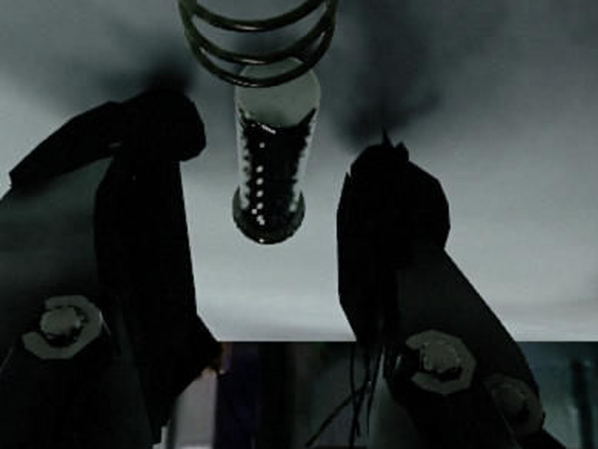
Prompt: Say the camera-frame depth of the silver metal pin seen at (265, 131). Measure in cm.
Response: 9.0cm.

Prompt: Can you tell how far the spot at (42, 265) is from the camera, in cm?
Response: 8.2cm.

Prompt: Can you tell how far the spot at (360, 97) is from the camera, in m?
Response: 0.109m.

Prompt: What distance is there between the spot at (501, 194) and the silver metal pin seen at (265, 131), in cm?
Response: 9.1cm.

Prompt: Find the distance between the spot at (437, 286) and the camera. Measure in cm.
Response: 10.2cm.

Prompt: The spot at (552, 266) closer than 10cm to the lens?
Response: No.

